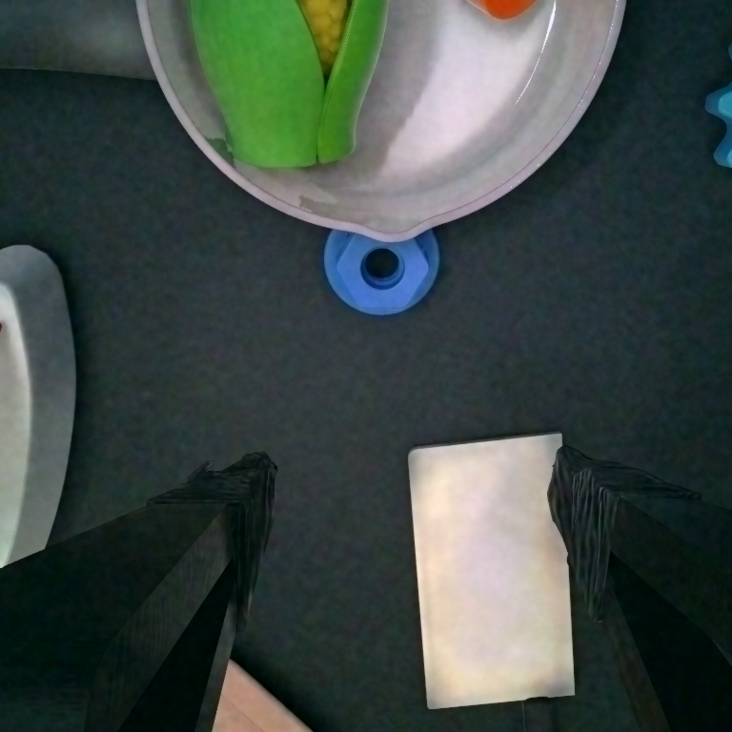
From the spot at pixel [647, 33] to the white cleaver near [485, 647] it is 0.207 m.
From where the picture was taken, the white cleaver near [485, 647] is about 0.286 m away.
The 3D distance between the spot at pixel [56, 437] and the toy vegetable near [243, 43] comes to 0.137 m.
